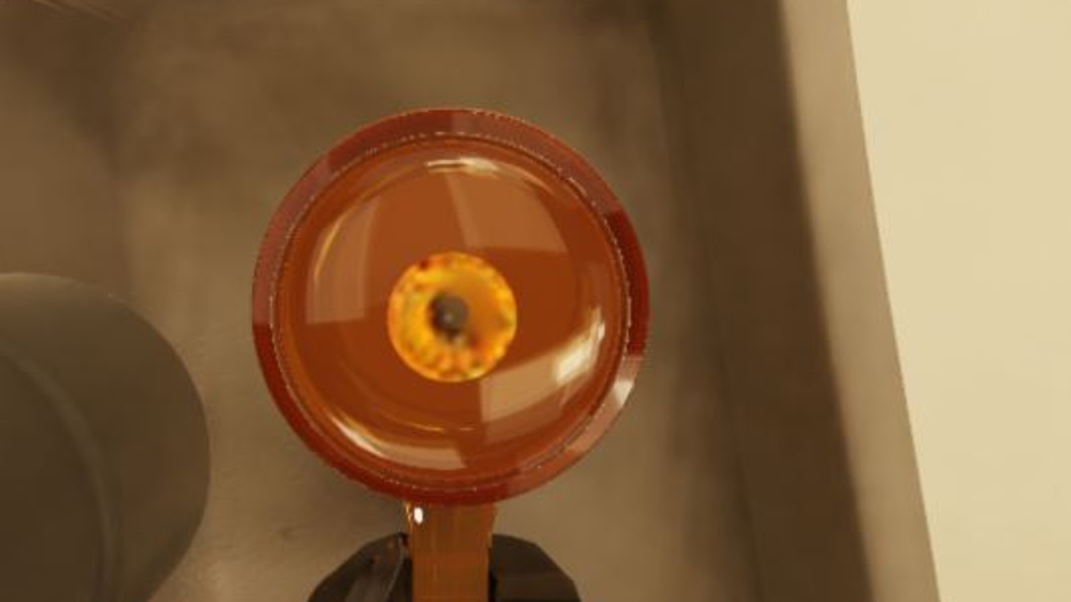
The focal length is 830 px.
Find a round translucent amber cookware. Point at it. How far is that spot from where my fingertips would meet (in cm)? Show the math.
Where the fingertips would meet: at (451, 584), depth ≈ 19.5 cm
Round translucent amber cookware: at (421, 335), depth ≈ 15.8 cm
Forward = object depth - fingertip depth = 15.8 - 19.5 = -3.7 cm
Right of the fingertips ≈ -0.5 cm
Down from the fingertips ≈ -6.4 cm
Total distance = √(forward² + right² + down²) = √((-3.7)² + (-0.5)² + (-6.4)²) = 7.4 cm
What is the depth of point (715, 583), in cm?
21.9
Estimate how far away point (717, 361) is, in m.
0.212
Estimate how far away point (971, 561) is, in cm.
15.8
